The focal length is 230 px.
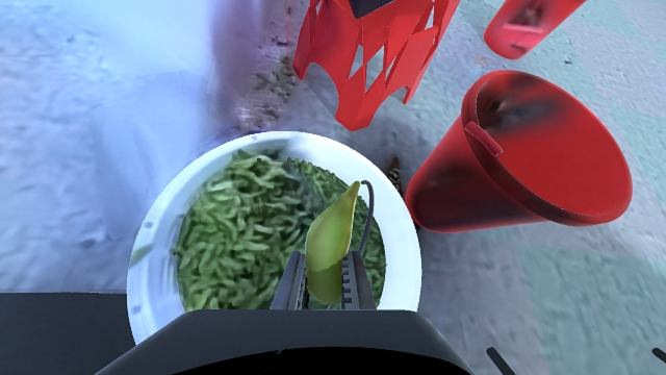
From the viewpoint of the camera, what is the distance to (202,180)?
1.215ft

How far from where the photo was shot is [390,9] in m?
0.476

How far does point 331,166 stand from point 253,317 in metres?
0.434

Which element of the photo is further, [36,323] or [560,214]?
[36,323]

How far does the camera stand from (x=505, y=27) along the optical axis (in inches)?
41.00

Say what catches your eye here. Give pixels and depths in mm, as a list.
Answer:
- stool [409,42]: 561 mm
- red bucket [520,117]: 512 mm
- pod shell [323,245]: 84 mm

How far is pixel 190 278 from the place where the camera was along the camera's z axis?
13.79 inches

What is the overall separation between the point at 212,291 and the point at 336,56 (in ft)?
2.013

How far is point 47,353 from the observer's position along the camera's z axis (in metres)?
0.394

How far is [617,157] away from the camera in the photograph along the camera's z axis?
40.8 cm

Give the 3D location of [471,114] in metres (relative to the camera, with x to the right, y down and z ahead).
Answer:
(0.222, -0.117, 0.371)

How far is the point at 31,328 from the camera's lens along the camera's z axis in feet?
1.321

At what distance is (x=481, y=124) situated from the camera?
1.803ft

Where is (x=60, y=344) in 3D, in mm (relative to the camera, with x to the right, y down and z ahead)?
(-473, 272, 402)

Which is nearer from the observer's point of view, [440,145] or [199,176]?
[199,176]

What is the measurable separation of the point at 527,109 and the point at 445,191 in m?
0.254

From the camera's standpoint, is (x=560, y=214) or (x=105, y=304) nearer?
(x=560, y=214)

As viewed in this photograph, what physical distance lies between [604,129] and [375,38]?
478 mm
